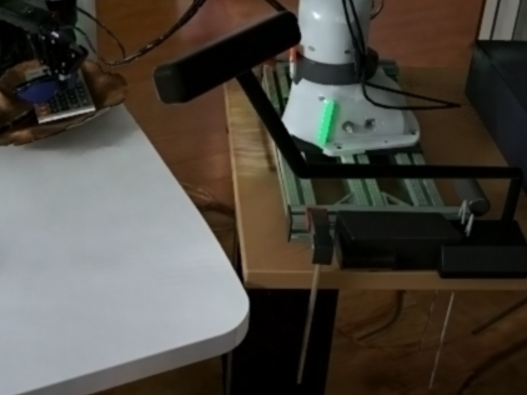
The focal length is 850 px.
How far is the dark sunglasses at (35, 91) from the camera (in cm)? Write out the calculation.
Actual size ~ 6.5 cm
Opposite edges: (19, 98), (56, 84)
Size in the image = sqrt((56 - 19)**2 + (98 - 84)**2) = 40 px
Depth = focal length * actual size / size in the image = 850 * 6.5 / 40 = 138.1 cm
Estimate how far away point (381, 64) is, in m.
1.616
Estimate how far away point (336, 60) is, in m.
1.275
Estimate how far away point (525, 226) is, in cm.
124.6
